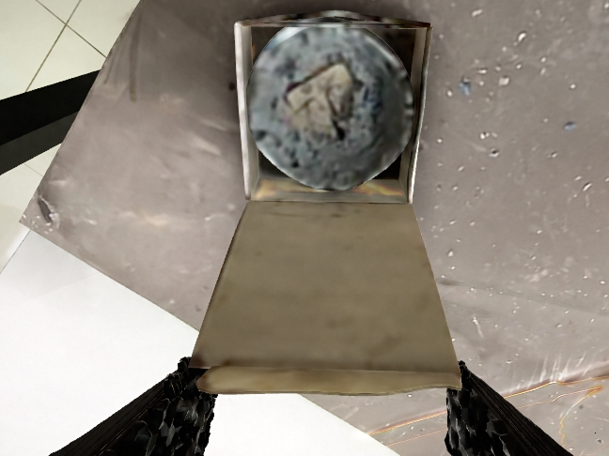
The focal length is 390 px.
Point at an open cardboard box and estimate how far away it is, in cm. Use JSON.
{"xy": [278, 330], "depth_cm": 8.3}
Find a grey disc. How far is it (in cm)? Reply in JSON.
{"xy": [336, 110], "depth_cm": 12.5}
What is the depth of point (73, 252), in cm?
15.9
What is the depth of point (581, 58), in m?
0.119
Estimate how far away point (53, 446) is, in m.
0.223
